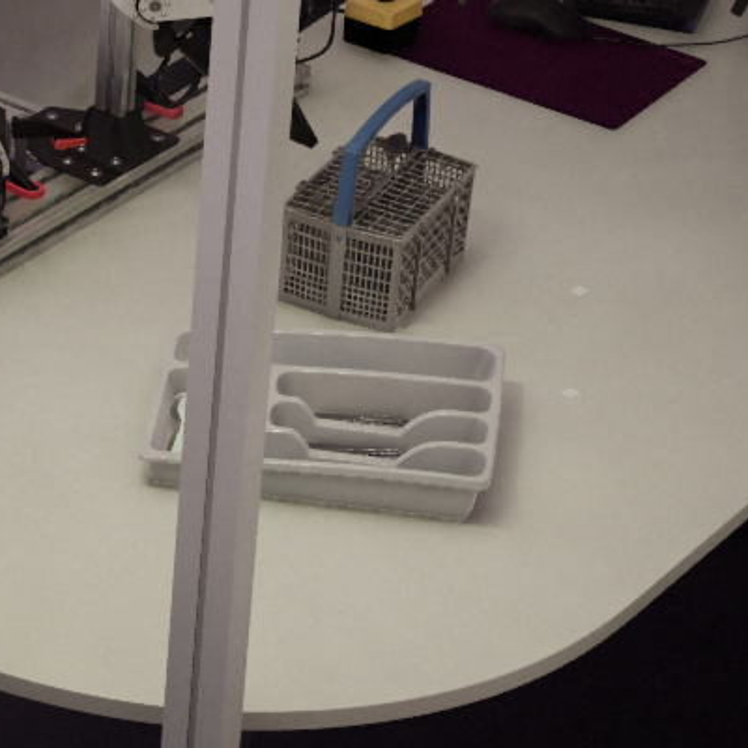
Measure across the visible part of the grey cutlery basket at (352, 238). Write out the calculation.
Actual span ≈ 18.4 cm
Opposite edges: (325, 163), (443, 276)
Span in the image = √((443 − 325)² + (276 − 163)²) = 163 px
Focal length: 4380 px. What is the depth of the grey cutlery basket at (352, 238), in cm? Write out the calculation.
Depth = focal length × actual span ÷ span in the image = 4380 × 18.4 ÷ 163 = 494.4 cm
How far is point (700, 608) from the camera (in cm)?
576.4
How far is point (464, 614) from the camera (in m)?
4.331
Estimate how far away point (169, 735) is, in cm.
411.1
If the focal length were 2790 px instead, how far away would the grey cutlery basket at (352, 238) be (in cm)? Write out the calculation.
Depth = focal length × actual span ÷ span in the image = 2790 × 18.4 ÷ 163 = 314.9 cm
